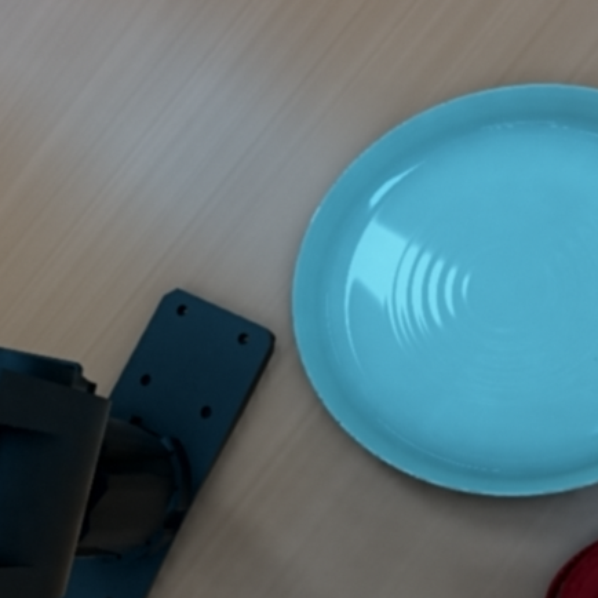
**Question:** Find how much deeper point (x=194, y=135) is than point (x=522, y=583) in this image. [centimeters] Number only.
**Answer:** 13.4

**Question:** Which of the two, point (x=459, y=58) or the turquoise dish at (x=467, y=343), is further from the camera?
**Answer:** point (x=459, y=58)

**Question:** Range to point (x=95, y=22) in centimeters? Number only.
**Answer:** 44.0

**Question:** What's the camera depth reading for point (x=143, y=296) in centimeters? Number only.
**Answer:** 35.5

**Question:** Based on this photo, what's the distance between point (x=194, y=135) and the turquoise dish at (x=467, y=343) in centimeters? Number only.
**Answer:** 20.1

